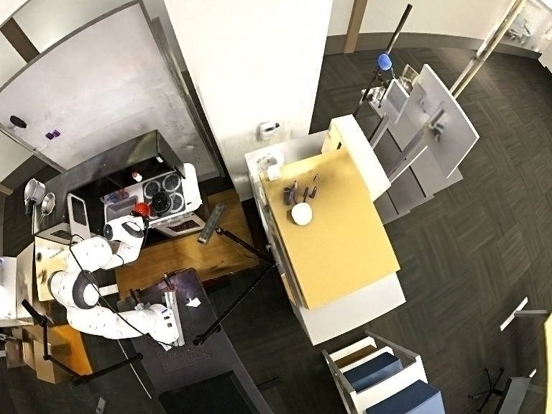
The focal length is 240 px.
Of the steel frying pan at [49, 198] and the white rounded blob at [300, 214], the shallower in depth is the white rounded blob.
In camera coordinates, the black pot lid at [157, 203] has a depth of one hundred twenty centimetres.
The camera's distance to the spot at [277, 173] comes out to seventy-nine centimetres.
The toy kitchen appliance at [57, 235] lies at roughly ninety-seven centimetres from the camera.
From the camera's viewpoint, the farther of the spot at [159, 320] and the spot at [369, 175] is the spot at [159, 320].
